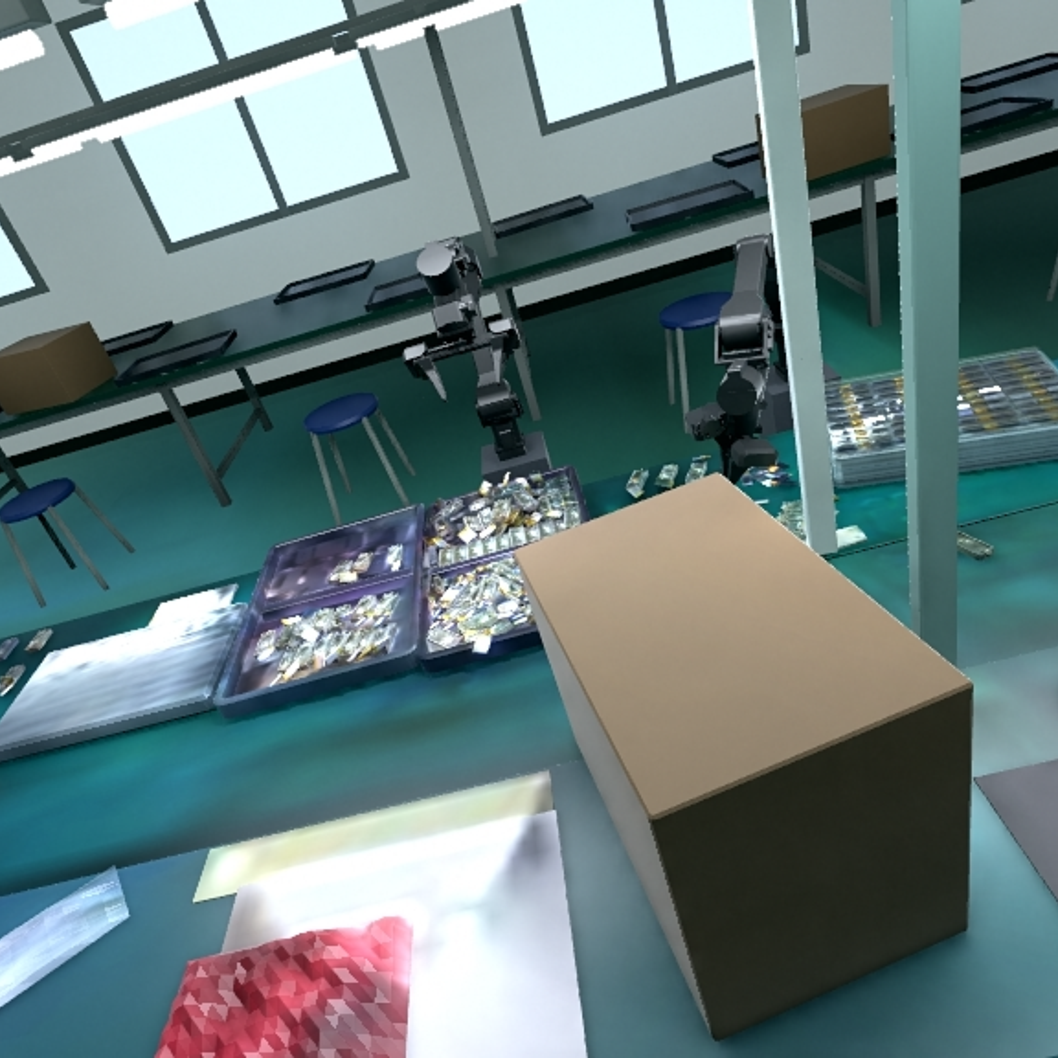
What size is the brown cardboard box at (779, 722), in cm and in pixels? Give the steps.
True span ≈ 45.6 cm
Edges: (674, 488), (888, 965)
Span in the image = √((888 - 674)² + (965 - 488)²) = 523 px
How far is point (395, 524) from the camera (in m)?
1.56
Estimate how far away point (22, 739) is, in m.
1.25
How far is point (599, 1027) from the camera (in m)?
0.69
